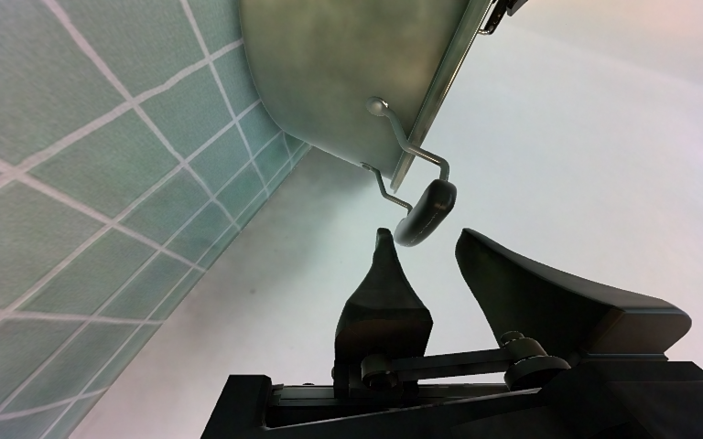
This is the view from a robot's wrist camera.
Query: how far ahead along the gripper direction is the pot seen at (323, 79)
(Unit: millimeters) Answer in JSON.
Result: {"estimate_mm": 45}
Query: Tell me the sideways offset of the pot seen at (323, 79) relative to the end effector. (Unit: millimeters) Answer in JSON. Positive means left.
Result: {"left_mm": 57}
Query: Compared with the jaws, is point (260, 49) on the left or the right? Answer in JSON.
Result: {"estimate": "left"}
Query: how much do we translate the arm in the plane at right angles to the fingers to target point (632, 281)
(Unit: millimeters) Answer in JSON. Count left and up as positive.
Result: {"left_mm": -306, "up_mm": -124}
Query: If the hand keeps moving straight where it points, how far until the fingertips are level with point (260, 49) (millimeters)? Answer in JSON.
Result: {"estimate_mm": 58}
